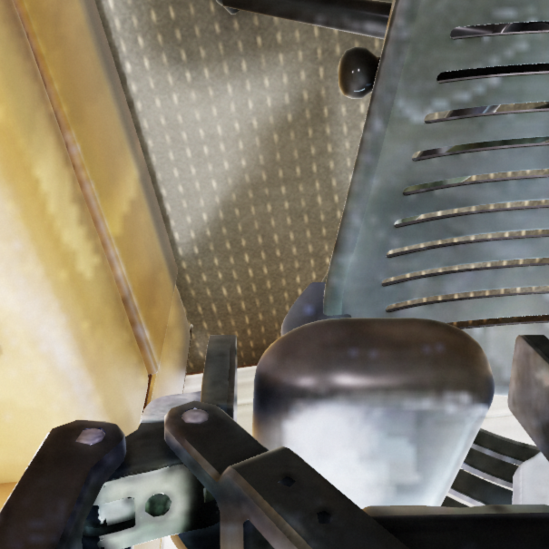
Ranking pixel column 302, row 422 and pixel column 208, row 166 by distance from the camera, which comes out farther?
pixel column 208, row 166
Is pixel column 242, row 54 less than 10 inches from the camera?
nope
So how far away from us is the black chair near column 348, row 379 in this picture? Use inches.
5.0
